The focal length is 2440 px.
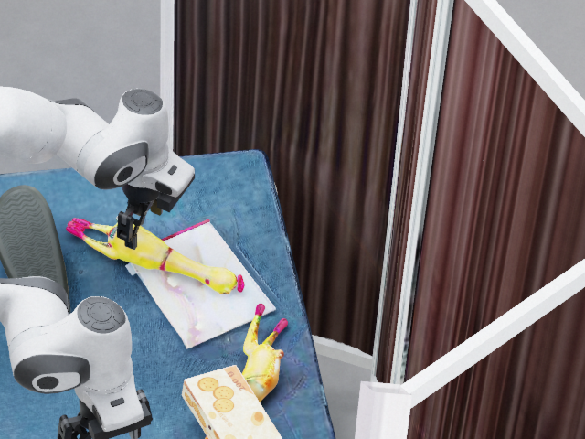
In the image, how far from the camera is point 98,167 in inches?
159.98

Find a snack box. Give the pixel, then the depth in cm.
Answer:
[227,417], 408.7 cm

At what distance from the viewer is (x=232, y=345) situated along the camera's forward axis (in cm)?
430.5

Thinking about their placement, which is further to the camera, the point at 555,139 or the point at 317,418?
the point at 317,418

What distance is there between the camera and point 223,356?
4.29 metres

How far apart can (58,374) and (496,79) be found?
2.507ft

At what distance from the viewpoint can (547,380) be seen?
3.74 m

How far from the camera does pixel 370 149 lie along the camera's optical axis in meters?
4.61

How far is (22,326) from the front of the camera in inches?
140.31

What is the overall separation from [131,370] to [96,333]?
13.4cm

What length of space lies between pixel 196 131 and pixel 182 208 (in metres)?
0.26

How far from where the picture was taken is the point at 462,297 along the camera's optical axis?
3901 millimetres

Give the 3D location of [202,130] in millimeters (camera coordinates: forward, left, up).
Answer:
(4717, 174, 172)

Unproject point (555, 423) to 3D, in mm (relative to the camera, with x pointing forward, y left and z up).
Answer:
(3791, -408, -317)

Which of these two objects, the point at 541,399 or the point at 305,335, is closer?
the point at 541,399

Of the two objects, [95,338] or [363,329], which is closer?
[95,338]

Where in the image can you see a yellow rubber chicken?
(146,249)

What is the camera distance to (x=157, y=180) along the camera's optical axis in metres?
4.17

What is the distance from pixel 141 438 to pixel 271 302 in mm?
372
